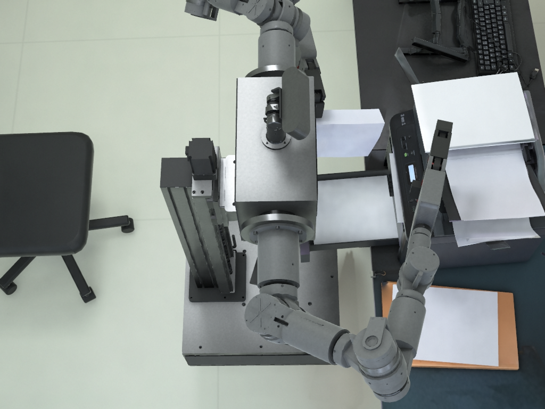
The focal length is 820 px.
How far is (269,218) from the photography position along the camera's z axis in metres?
1.788

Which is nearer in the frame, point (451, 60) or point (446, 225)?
point (446, 225)

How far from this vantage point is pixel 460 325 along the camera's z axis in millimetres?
2307

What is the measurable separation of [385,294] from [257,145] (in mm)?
731

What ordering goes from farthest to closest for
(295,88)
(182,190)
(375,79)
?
1. (375,79)
2. (182,190)
3. (295,88)

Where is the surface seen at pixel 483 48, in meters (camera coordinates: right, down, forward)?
(0.686, -0.508, 2.671)

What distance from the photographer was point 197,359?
2.726 metres

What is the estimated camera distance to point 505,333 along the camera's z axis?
2295 millimetres

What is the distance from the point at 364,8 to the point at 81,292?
1463 mm

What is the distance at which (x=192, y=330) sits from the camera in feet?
8.840

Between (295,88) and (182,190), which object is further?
(182,190)

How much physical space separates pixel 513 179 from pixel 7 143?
1739 millimetres

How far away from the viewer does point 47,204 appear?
2801 millimetres

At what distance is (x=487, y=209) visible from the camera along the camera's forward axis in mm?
2106

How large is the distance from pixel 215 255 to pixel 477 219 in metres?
0.750

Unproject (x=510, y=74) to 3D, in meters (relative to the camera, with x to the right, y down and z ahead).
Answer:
(0.663, -0.361, 2.290)

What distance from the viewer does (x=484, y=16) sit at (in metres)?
2.727
